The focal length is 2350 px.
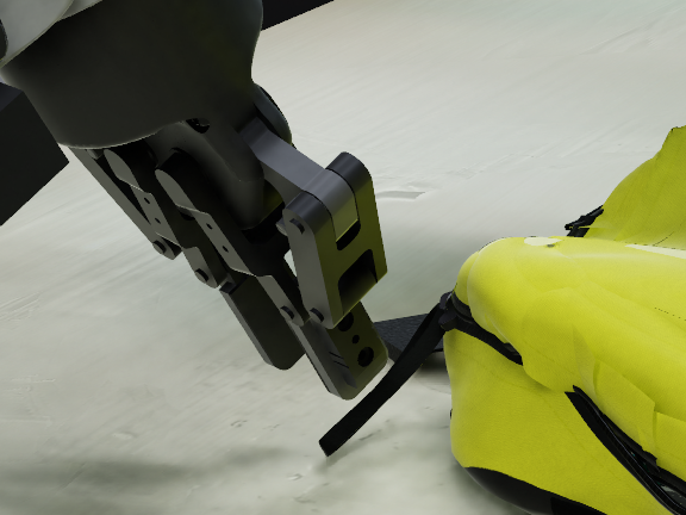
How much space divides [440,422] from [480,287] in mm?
84

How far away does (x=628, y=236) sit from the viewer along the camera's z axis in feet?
2.68

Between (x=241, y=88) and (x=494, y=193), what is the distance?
39.5 cm

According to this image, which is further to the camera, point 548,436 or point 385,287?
point 385,287

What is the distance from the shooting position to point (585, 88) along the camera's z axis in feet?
3.95

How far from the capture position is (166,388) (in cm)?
82.3

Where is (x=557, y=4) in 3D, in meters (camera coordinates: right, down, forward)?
(0.128, -0.151, 1.401)

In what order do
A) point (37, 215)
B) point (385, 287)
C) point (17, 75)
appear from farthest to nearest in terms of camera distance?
point (37, 215), point (385, 287), point (17, 75)

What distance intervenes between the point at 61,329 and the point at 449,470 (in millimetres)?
203

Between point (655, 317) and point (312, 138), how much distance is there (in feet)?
1.59

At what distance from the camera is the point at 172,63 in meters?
0.63

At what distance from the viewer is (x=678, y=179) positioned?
0.83 m

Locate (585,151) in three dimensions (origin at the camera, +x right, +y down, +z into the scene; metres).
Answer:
(0.113, -0.049, 1.090)

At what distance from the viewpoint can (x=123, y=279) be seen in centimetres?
93.9

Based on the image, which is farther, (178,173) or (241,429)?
(241,429)

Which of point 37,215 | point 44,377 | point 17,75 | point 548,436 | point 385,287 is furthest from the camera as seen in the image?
point 37,215

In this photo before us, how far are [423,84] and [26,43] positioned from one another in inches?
25.04

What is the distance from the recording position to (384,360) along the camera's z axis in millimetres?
728

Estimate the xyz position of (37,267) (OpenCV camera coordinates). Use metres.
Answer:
(-0.125, 0.004, 0.958)

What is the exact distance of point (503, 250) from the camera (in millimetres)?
728

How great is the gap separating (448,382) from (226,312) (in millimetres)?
115

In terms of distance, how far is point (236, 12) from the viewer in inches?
25.39

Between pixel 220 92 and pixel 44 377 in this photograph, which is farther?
pixel 44 377
